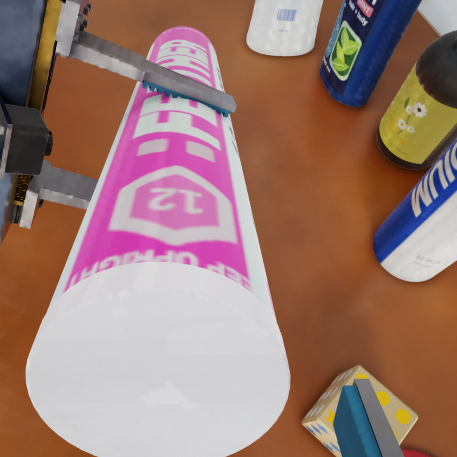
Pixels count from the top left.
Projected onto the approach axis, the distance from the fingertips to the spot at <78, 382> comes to 0.2 in.
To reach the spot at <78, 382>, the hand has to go left.
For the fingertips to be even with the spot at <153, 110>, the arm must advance 5.6 in.
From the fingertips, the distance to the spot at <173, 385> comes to 0.3 in.
